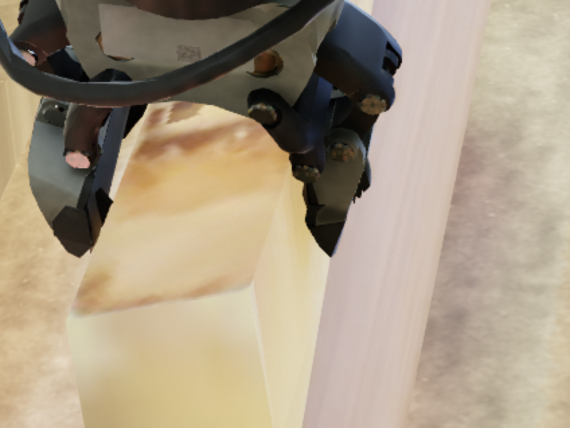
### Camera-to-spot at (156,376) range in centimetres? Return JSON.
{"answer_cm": 73.0}

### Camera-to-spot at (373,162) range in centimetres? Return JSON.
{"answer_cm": 104.9}

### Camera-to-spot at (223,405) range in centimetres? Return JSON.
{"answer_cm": 73.4}

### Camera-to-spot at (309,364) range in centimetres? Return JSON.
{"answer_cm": 80.2}

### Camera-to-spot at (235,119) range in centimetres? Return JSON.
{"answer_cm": 81.6}

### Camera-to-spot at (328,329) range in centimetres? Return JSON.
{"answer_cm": 94.9}

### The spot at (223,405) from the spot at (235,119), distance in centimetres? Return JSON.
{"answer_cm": 11.5}

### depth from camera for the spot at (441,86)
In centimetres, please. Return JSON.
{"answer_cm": 128.4}

